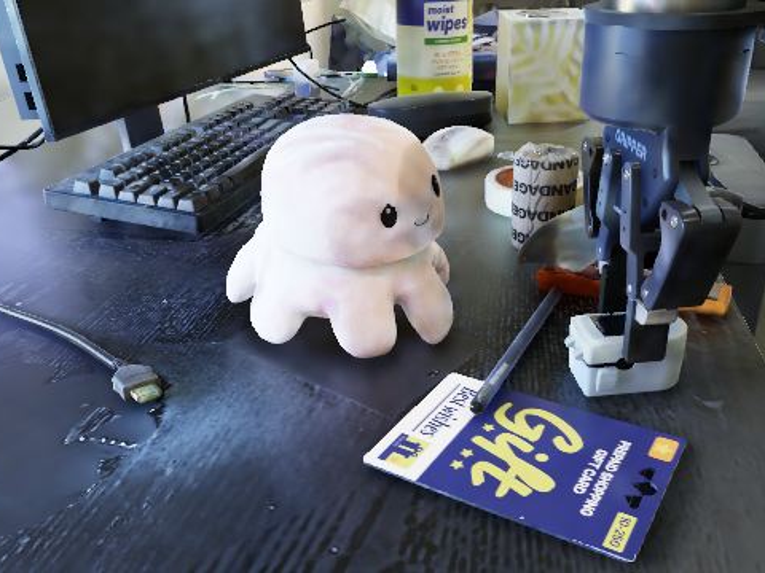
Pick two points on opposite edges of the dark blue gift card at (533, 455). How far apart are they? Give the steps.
Real size: about 13.1 cm
Endpoints: (412, 410), (659, 502)
Size in pixels = sqrt((659 - 412)^2 + (502 - 410)^2) = 264 px
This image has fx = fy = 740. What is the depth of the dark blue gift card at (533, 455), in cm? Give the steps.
Depth = focal length * real size / size in pixels = 740 * 13.1 / 264 = 36.7 cm
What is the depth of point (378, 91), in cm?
120.7
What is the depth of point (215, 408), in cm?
41.0
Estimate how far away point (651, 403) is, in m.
0.399
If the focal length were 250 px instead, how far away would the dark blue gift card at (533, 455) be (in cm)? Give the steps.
Depth = focal length * real size / size in pixels = 250 * 13.1 / 264 = 12.4 cm
